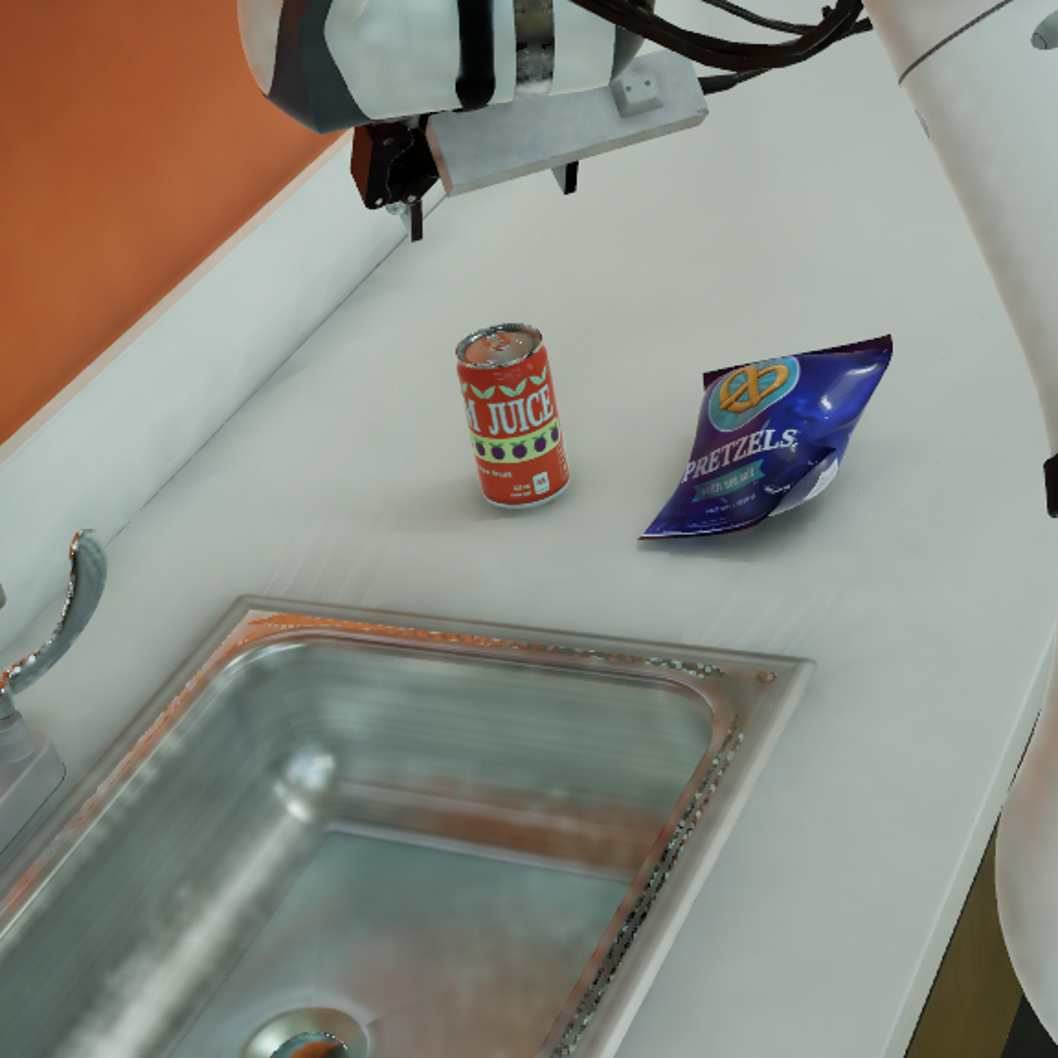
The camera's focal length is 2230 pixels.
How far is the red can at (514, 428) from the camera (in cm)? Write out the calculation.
Actual size ≈ 11.4 cm
Edges: (494, 325), (530, 506)
Apparent size = √((530 - 494)² + (506 - 325)²) = 185 px
Depth = focal length · actual size / apparent size = 2230 · 11.4 / 185 = 137.4 cm
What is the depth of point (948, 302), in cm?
149.9
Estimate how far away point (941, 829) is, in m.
1.06
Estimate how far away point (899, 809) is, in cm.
107.9
